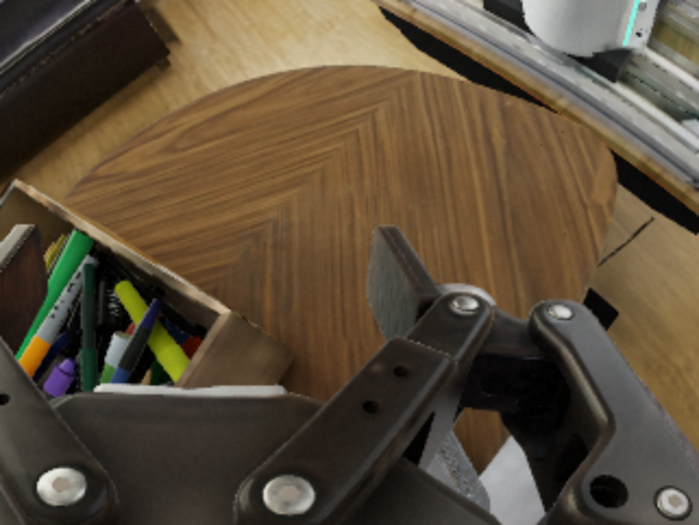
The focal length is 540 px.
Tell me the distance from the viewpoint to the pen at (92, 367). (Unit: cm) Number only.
30.6
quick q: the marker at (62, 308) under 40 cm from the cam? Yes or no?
yes
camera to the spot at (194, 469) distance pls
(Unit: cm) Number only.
6.6
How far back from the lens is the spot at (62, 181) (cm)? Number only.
176.7
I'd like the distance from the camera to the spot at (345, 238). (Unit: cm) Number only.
37.2
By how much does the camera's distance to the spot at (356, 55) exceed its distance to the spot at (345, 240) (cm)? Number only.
135.4
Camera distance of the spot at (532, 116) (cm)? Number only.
37.8
